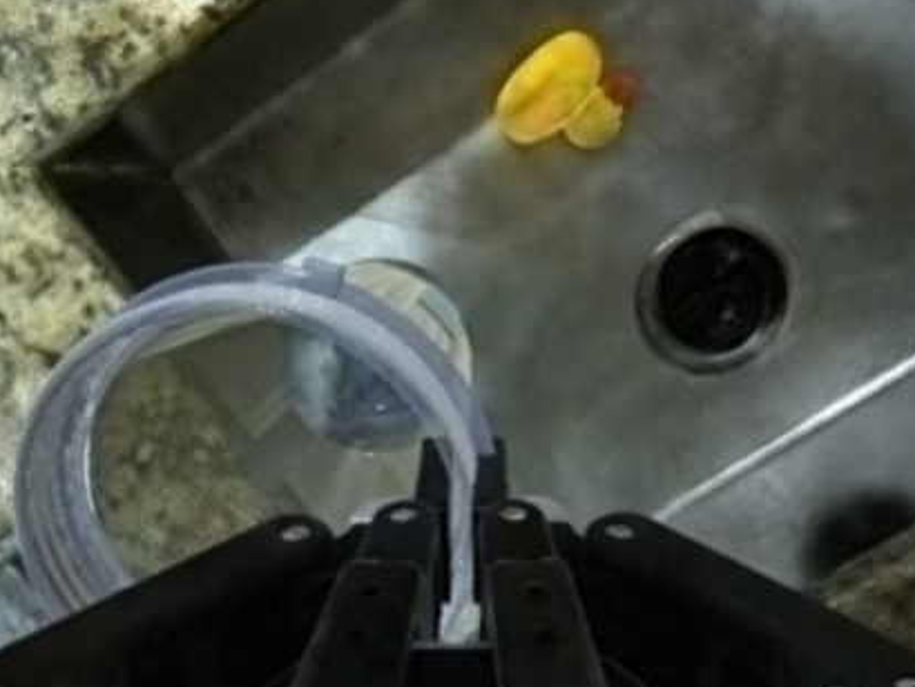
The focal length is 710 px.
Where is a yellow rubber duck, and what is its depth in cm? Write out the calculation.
Position in the image: (559, 85)
Endpoints: (524, 62), (604, 142)
Size in pixels = √((604 − 524)² + (142 − 62)²) = 113 px
True size ≈ 6.9 cm
Distance = focal length × true size / size in pixels = 710 × 6.9 / 113 = 43.4 cm
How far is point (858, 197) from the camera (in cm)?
46.7
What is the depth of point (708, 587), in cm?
10.4
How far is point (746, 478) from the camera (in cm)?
48.8
